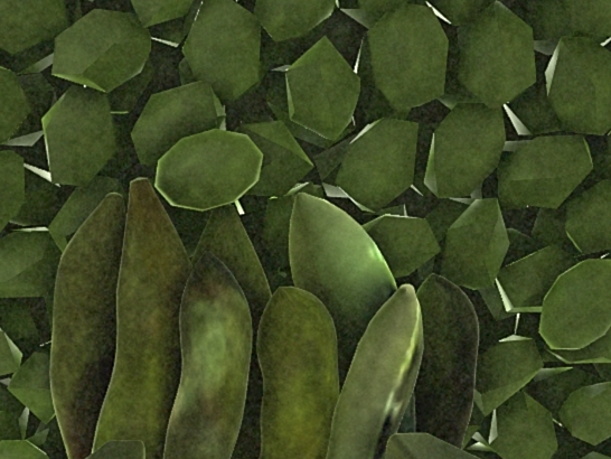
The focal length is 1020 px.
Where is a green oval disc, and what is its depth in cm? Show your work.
Position in the image: (222, 160)
Opposite edges: (154, 185), (262, 154)
Size in the image = √((262 - 154)² + (185 - 154)²) = 112 px
Physical size ≈ 1.4 cm
Distance = focal length · physical size / size in the image = 1020 · 1.4 / 112 = 12.8 cm
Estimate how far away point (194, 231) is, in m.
0.134
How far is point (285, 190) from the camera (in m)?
0.134
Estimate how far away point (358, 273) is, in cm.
12.6
